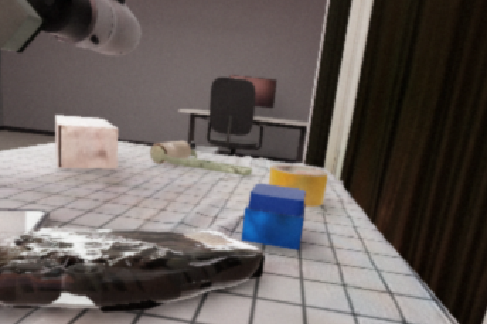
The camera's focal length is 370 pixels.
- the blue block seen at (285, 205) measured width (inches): 2.5
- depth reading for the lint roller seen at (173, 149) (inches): 31.3
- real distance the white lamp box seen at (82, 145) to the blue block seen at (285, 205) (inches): 17.0
